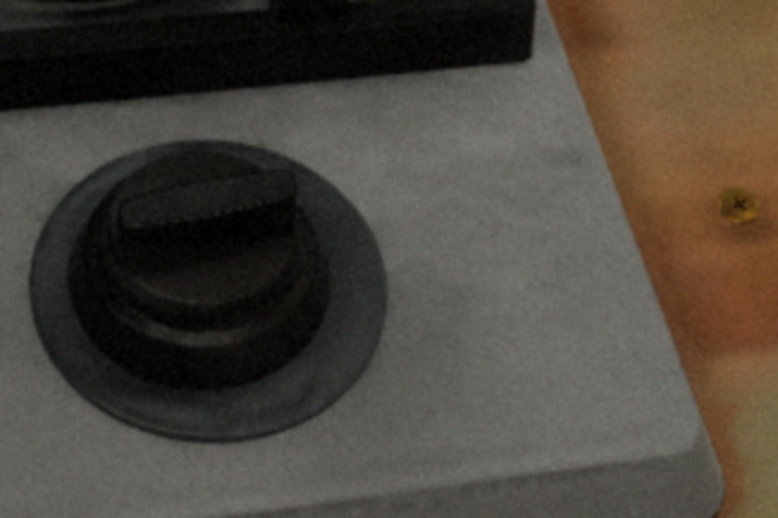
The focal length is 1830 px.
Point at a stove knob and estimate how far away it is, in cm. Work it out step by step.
Position in the image: (242, 273)
Edge pixels: (78, 324), (312, 225)
Size in the image = √((312 − 78)² + (324 − 225)²) = 254 px
True size ≈ 3.5 cm
Depth = focal length × true size / size in the image = 1830 × 3.5 / 254 = 25.2 cm
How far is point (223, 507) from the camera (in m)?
0.240
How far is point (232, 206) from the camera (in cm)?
24.1
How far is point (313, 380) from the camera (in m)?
0.250
